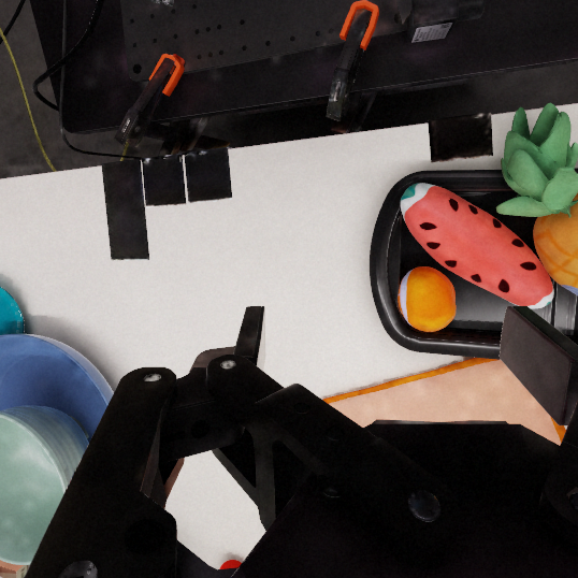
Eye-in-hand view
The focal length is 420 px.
[INFO] measured depth of the orange rounded toy near (423, 308): 34 cm
[INFO] measured depth of the spot at (504, 366): 37 cm
[INFO] measured depth of the spot at (376, 123): 107 cm
[INFO] measured depth of the watermelon toy near (487, 258): 32 cm
[INFO] measured depth of the spot at (17, 95): 133 cm
[INFO] measured depth of the spot at (226, 37): 41 cm
